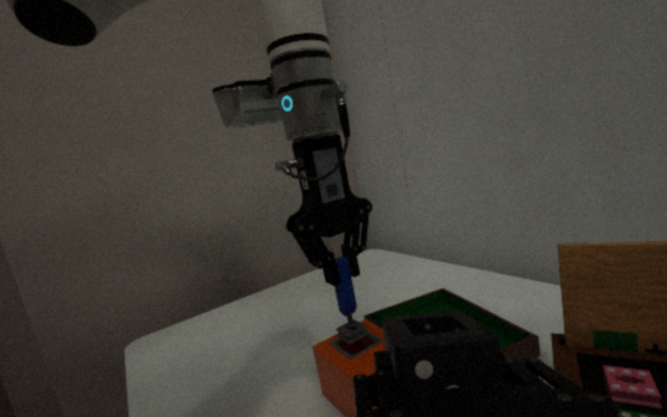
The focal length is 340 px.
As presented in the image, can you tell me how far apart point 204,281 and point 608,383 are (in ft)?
2.42

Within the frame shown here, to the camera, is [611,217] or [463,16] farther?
[463,16]

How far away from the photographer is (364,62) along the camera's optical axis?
0.78 m

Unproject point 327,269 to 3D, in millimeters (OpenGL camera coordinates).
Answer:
(-6, -62, -346)

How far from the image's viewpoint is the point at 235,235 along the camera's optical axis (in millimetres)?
816

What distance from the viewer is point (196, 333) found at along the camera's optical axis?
1.995 ft

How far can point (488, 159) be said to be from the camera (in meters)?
0.58

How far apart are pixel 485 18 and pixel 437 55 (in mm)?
101

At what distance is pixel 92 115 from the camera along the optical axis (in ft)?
2.18

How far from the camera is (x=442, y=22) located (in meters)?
0.59

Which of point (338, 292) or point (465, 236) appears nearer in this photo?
point (338, 292)

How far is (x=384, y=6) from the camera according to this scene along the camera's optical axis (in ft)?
2.26

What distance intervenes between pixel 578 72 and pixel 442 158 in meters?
0.26

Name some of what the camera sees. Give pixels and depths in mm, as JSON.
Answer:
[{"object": "key", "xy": [344, 306], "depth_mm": 355}]

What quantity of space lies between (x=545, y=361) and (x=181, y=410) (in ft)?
1.38

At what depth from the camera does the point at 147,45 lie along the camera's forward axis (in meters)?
0.71

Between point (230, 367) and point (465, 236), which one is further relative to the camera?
point (465, 236)

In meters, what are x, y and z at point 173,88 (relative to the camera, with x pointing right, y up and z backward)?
(-0.338, 0.253, -0.736)
